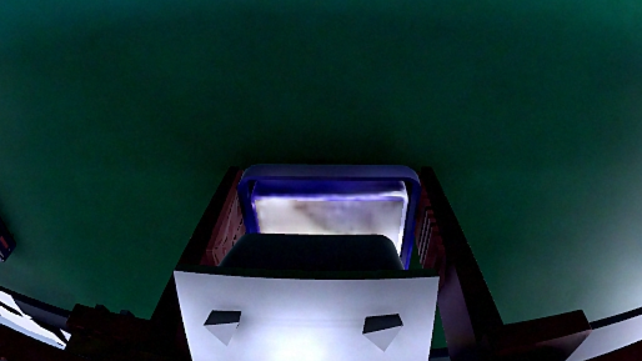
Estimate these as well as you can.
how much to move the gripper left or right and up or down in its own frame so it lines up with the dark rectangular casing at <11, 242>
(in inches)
9.7 left, 2.6 down
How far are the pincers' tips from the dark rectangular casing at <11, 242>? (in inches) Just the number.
10.0
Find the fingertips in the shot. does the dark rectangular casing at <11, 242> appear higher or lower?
lower
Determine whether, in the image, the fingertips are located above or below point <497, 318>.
above
